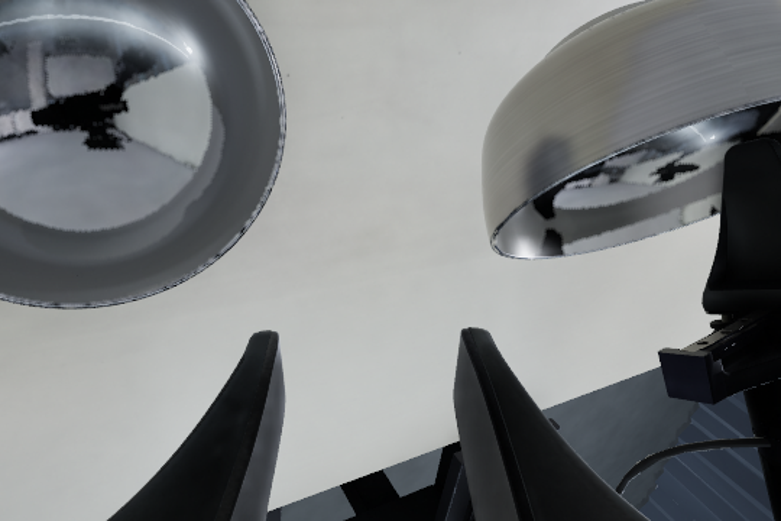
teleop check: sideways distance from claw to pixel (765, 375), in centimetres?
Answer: About 15.1 centimetres to the right.
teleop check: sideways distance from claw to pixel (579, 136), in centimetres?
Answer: About 6.5 centimetres to the right.
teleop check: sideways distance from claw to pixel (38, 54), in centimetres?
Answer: About 12.8 centimetres to the left.
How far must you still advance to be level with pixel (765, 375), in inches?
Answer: Pixel (765, 375): 2.1 inches.
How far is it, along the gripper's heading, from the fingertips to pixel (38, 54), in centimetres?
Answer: Something like 12.9 centimetres.
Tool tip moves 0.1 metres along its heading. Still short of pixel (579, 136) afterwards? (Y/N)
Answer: N
